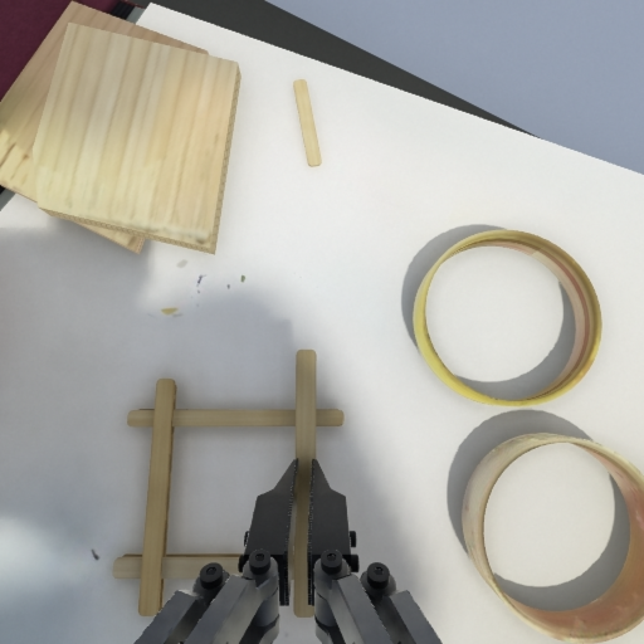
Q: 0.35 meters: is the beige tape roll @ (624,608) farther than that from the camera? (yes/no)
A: no
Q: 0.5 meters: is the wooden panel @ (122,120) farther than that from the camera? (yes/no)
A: no
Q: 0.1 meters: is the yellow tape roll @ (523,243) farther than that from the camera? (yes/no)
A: yes
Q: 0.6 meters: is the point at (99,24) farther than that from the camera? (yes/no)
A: no
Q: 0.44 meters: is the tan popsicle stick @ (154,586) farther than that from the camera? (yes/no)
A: no
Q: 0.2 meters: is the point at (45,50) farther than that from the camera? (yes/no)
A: yes
